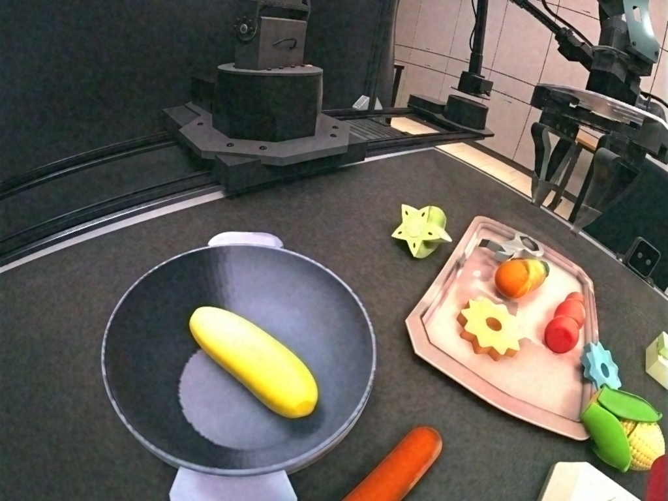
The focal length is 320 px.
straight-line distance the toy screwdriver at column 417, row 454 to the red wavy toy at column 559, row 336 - 5.8 in
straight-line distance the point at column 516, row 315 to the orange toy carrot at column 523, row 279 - 1.2 in
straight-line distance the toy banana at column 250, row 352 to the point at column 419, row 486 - 4.3 in
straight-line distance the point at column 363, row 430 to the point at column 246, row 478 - 3.2 in
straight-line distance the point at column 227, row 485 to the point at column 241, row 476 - 0.2 in
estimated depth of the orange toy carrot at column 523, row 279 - 8.7 in
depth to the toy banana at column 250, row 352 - 5.6 in
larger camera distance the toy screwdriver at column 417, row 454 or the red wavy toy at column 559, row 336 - the red wavy toy
